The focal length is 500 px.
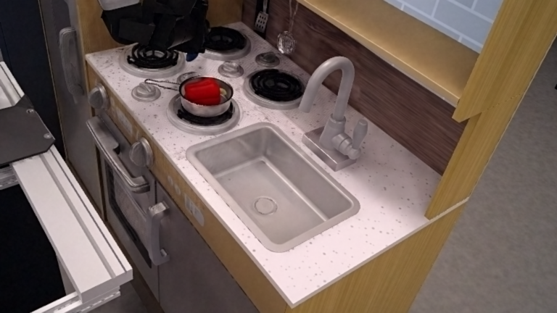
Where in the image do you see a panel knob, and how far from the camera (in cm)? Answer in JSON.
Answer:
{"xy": [138, 153], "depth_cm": 90.3}

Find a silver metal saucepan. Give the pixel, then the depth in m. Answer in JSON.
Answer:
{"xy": [200, 109], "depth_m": 0.875}

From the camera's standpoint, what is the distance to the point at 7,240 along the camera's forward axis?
0.884 m

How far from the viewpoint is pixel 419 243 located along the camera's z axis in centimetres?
83.3

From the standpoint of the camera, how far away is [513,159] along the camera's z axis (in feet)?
6.514

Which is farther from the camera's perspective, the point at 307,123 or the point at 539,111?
the point at 539,111

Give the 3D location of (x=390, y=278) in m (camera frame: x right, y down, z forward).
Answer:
(0.189, 0.206, 0.852)

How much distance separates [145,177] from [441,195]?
543 mm

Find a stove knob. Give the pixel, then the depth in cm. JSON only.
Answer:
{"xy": [150, 90], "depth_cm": 93.4}

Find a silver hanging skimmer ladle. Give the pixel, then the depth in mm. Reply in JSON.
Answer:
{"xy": [282, 41], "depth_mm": 1022}

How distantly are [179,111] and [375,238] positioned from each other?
0.405 metres

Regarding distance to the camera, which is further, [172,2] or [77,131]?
[77,131]

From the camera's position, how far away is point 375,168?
0.874 metres

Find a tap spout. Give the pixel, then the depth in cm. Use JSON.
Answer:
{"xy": [318, 74], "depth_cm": 73.7}

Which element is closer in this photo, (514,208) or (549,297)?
(549,297)

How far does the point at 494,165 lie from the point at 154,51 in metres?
1.429

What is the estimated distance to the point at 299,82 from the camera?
1018mm

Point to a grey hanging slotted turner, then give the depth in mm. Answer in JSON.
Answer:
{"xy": [265, 14], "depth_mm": 1068}

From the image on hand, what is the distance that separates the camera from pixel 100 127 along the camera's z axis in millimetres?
1060

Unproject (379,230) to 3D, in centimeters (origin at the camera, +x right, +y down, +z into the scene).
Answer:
(15.4, 11.2, 76.6)

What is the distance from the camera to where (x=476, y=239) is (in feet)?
5.346

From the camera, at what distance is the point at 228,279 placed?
31.51 inches

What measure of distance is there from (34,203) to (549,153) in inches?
78.47
